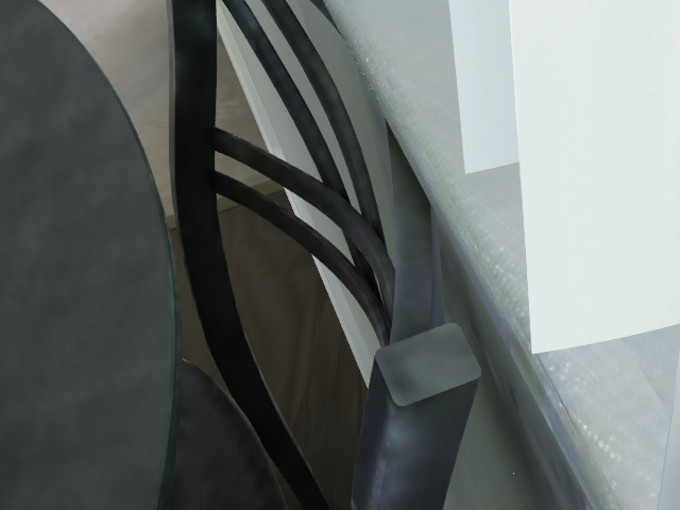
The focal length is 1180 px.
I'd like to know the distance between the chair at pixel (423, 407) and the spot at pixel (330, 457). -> About 1.01 m apart.
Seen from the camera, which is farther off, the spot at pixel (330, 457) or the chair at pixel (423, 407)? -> Looks like the spot at pixel (330, 457).
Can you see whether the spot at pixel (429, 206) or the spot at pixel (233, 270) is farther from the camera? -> The more distant is the spot at pixel (233, 270).
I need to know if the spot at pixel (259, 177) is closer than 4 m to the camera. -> yes
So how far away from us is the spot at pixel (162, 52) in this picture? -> 1.91 m from the camera.
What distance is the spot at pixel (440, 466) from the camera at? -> Roughly 0.44 m.
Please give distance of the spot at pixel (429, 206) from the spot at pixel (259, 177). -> They're about 1.23 m apart.
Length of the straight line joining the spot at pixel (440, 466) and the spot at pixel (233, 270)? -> I get 1.17 m.
